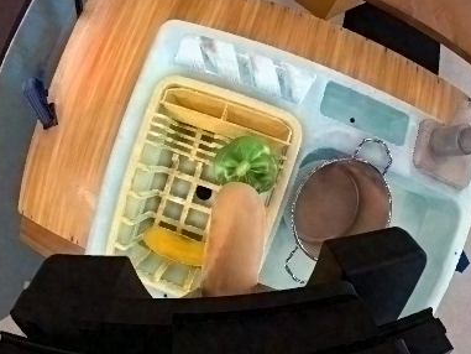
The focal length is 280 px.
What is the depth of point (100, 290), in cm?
4.1
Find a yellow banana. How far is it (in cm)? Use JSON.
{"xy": [179, 244], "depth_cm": 25.3}
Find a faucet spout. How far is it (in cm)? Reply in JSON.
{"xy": [455, 136], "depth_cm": 17.6}
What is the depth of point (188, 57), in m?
0.221
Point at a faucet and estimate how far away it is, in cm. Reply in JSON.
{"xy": [422, 152], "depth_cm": 21.4}
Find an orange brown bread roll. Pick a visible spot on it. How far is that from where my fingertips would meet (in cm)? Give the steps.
Where the fingertips would meet: at (226, 291), depth: about 14.8 cm
Orange brown bread roll: at (228, 237), depth: about 13.9 cm
Forward = object depth - fingertip depth = 13.9 - 14.8 = -0.9 cm
Right of the fingertips: about 0.0 cm
Down from the fingertips: about -3.6 cm
Straight-line distance = sqrt(forward^2 + right^2 + down^2) = sqrt((-0.9)^2 + 0.0^2 + (-3.6)^2) = 3.7 cm
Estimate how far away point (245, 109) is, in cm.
22.6
